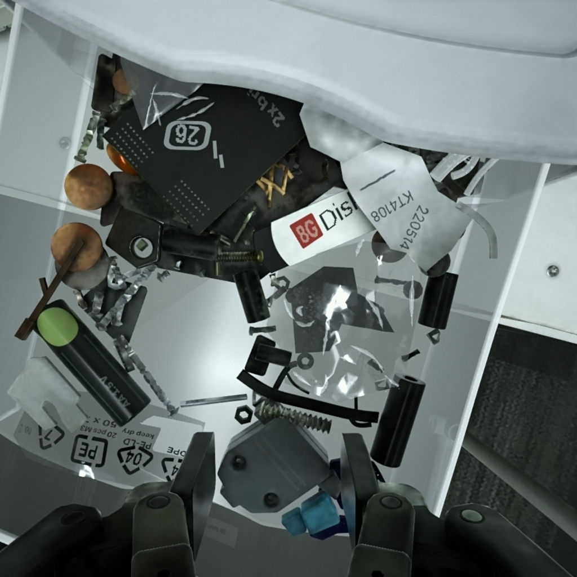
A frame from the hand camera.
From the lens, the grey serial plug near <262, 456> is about 6.8 inches away.
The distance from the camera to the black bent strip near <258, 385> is 7.0 inches.
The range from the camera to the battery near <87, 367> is 6.7 inches.
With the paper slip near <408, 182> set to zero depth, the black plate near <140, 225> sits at 1.1 inches.
